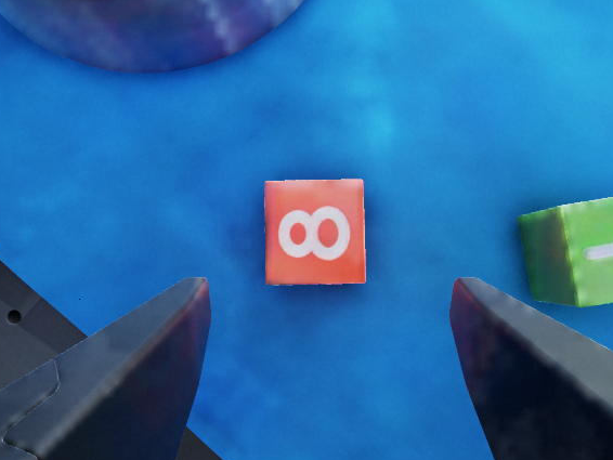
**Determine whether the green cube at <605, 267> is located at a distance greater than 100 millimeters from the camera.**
yep

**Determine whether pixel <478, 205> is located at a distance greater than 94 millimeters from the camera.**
yep

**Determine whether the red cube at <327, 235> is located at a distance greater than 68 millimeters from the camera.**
yep

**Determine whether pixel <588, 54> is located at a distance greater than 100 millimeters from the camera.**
yep

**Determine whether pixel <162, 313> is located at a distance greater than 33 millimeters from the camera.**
yep

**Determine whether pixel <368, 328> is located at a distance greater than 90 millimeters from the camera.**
yep

